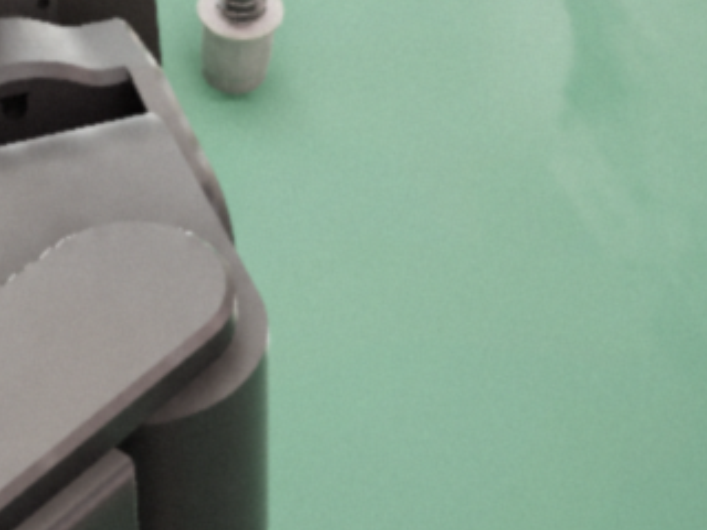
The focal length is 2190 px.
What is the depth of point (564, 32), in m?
0.82
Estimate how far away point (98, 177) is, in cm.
48.7
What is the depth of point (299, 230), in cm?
75.4
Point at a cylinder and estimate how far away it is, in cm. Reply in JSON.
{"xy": [239, 54], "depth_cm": 77.7}
